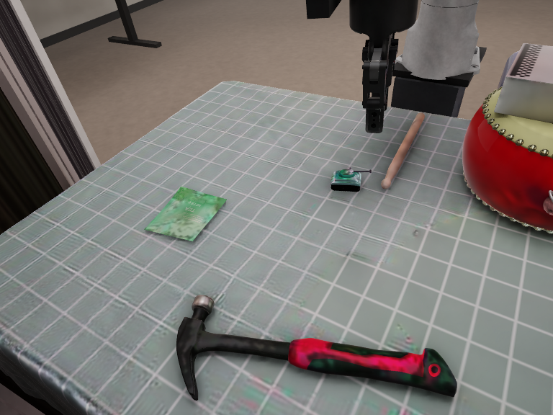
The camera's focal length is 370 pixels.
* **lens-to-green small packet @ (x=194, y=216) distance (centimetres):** 54.3
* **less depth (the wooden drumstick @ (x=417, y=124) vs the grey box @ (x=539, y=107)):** grey box
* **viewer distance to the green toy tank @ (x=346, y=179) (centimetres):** 55.4
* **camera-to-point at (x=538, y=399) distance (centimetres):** 33.3
